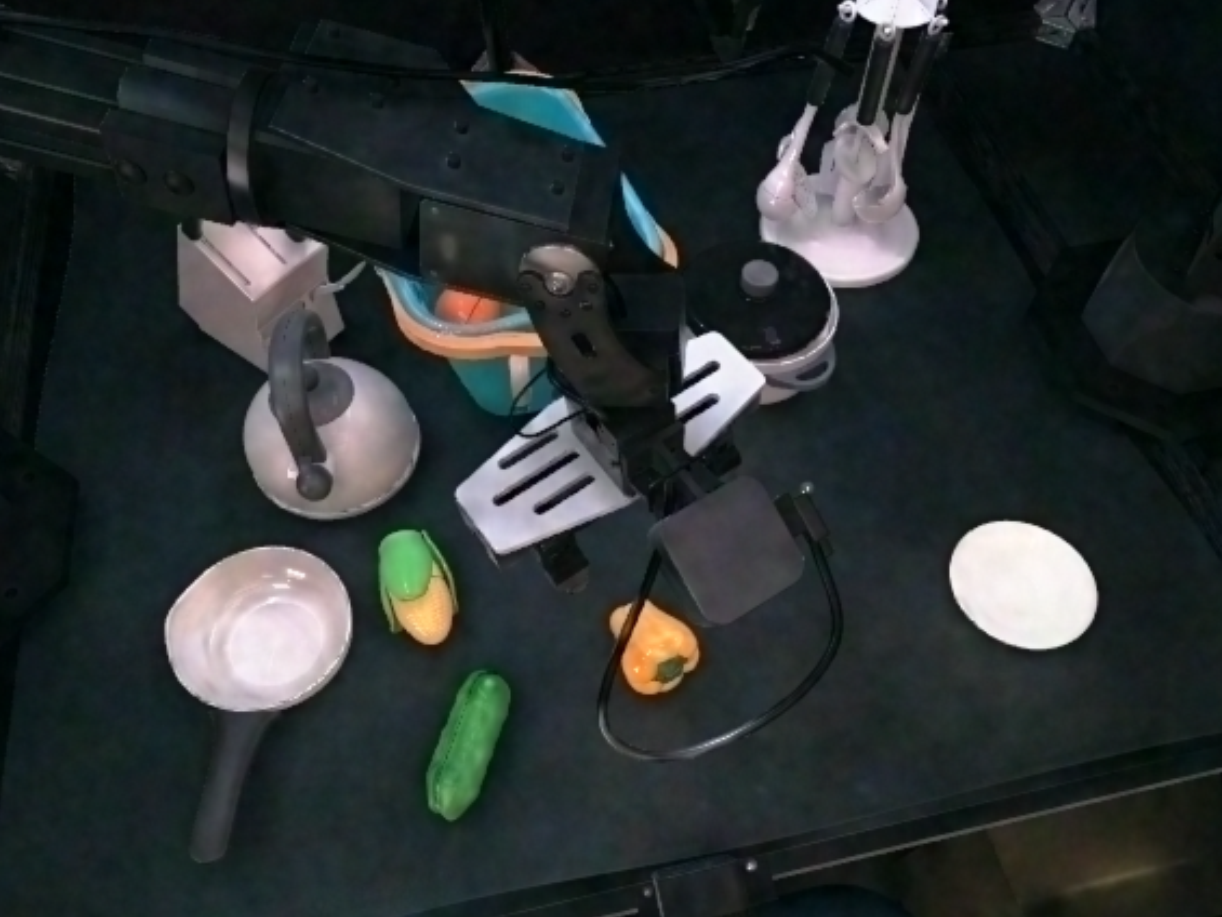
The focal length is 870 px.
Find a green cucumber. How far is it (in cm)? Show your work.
Position in the image: (470, 732)
Endpoints: (441, 814), (493, 670)
Apparent size = √((493 - 441)² + (814 - 670)²) = 153 px
Physical size ≈ 9.1 cm
Distance from the camera = focal length · physical size / apparent size = 870 · 9.1 / 153 = 51.7 cm
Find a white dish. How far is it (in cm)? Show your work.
Position in the image: (1013, 569)
Endpoints: (952, 585), (1096, 585)
Apparent size = 1096 - 952 = 144 px
Physical size ≈ 9.8 cm
Distance from the camera = focal length · physical size / apparent size = 870 · 9.8 / 144 = 59.2 cm
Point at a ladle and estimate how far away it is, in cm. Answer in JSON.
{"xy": [872, 206], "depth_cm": 70.4}
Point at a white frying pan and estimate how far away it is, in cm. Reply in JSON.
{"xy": [299, 630], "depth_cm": 58.4}
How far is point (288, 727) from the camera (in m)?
0.556
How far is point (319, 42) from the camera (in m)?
0.277
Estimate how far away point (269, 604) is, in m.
0.593
